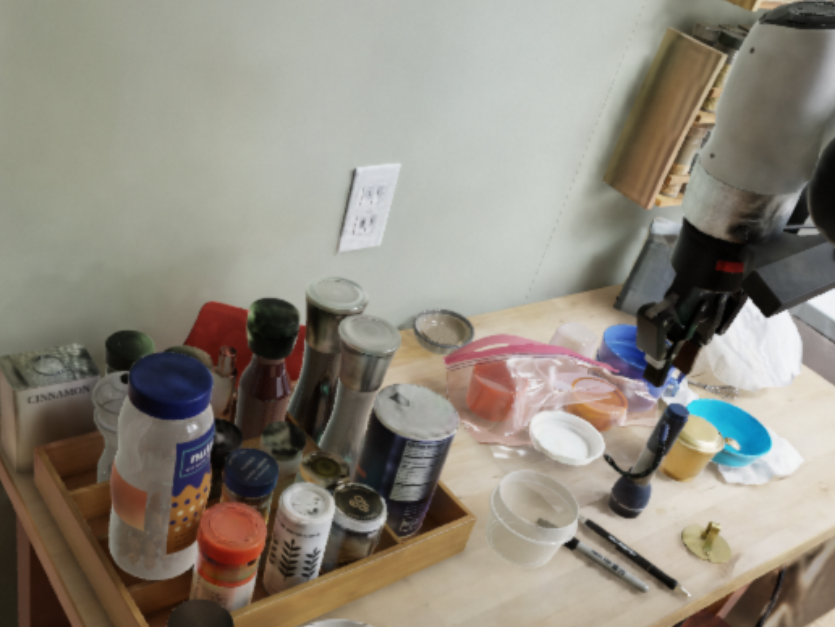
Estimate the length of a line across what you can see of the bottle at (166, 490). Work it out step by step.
Actual size: about 7.9 cm
Endpoints: (110, 485), (208, 494)
Apparent size = sqrt((208 - 110)^2 + (494 - 485)^2) = 98 px
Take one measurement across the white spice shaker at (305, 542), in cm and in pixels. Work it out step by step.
Actual size: about 4.9 cm
Endpoints: (271, 535), (324, 546)
Apparent size = sqrt((324 - 271)^2 + (546 - 535)^2) = 54 px
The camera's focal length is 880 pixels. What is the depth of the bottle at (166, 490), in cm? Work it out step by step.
Depth = focal length * actual size / apparent size = 880 * 7.9 / 98 = 70.9 cm
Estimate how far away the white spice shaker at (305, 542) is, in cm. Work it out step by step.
Depth = focal length * actual size / apparent size = 880 * 4.9 / 54 = 79.9 cm
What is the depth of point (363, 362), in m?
0.86
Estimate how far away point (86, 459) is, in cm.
89.2
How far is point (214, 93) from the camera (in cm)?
85.8
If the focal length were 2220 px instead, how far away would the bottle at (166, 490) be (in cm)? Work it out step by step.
Depth = focal length * actual size / apparent size = 2220 * 7.9 / 98 = 179.0 cm
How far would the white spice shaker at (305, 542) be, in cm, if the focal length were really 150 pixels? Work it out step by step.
Depth = focal length * actual size / apparent size = 150 * 4.9 / 54 = 13.6 cm
